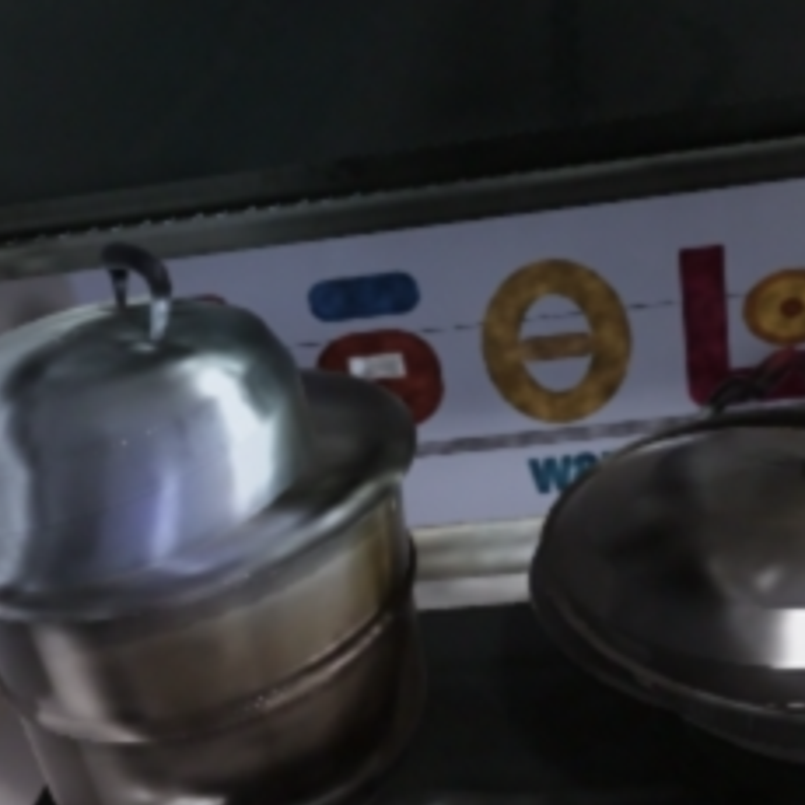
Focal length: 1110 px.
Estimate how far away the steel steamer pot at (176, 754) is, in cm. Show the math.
Physical size ≈ 27.1 cm
Edges: (38, 760), (409, 533)
Size in the image = √((409 - 38)² + (760 - 533)²) = 435 px
Distance from the camera = focal length · physical size / size in the image = 1110 · 27.1 / 435 = 69.2 cm
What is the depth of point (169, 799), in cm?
67.2
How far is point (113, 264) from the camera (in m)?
0.688
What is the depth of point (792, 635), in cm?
60.3
